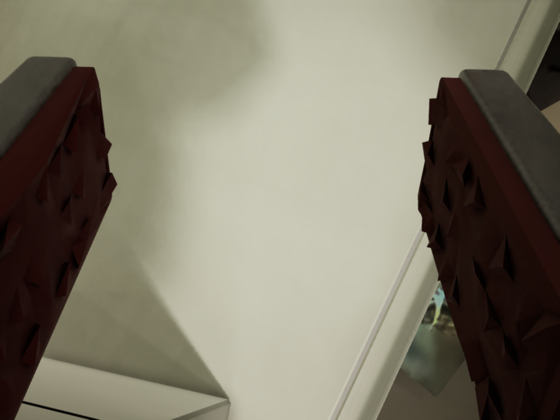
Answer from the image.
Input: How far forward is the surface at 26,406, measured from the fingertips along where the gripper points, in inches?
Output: 1.7in
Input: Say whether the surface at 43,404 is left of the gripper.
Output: yep
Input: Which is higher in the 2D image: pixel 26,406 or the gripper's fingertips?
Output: the gripper's fingertips
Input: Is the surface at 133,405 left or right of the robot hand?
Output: left
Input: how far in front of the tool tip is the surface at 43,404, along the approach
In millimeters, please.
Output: 49mm
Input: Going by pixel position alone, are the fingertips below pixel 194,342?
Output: nope
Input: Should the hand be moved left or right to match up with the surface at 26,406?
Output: left
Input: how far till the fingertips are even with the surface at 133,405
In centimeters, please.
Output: 6.7cm
